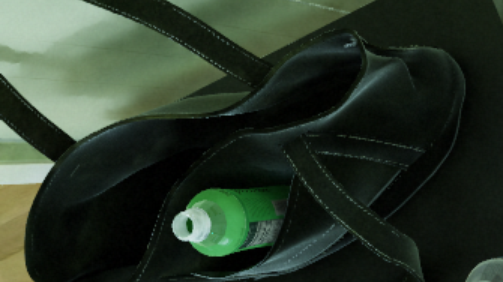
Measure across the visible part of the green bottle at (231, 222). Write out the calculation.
Actual span: about 6.0 cm
Opposite edges: (229, 189), (233, 251)
Span in the image = sqrt((233 - 229)^2 + (251 - 189)^2) = 62 px
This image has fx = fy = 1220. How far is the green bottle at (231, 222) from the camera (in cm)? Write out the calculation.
Distance from the camera = focal length * actual span / span in the image = 1220 * 6.0 / 62 = 118.1 cm
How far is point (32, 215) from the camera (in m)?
1.23
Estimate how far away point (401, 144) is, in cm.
132.0
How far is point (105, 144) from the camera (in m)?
1.25
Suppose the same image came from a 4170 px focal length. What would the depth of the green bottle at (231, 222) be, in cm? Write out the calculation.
Distance from the camera = focal length * actual span / span in the image = 4170 * 6.0 / 62 = 403.5 cm
